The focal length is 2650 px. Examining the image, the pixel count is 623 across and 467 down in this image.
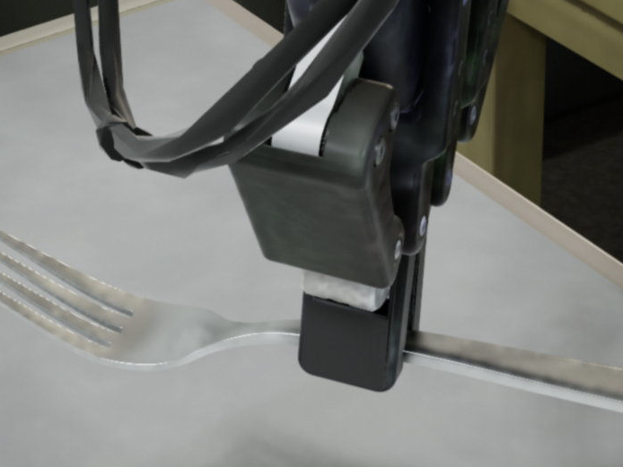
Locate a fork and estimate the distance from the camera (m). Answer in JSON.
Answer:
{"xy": [170, 324], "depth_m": 0.594}

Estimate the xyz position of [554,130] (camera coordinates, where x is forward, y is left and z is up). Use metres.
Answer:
(2.313, -0.212, 0.090)

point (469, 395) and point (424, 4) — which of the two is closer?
point (424, 4)

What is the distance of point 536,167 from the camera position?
1.816 metres

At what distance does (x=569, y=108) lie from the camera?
221.7 centimetres

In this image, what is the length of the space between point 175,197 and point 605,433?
16.6 cm

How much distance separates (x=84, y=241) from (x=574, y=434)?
163 millimetres

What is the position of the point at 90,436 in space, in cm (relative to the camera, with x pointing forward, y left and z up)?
(67.9, 5.7, -5.2)

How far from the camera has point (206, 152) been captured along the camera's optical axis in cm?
44.3

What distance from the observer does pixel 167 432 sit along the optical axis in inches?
26.74

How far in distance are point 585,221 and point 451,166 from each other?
1.638 metres

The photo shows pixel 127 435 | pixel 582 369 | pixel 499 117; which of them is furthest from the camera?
pixel 499 117

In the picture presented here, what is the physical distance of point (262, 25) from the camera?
86.8cm

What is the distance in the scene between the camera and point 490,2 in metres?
0.531

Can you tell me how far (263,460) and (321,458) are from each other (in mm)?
15

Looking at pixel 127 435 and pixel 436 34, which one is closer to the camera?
pixel 436 34

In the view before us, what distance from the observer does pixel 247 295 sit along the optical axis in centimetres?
73.2

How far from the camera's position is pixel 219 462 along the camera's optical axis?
2.192 ft
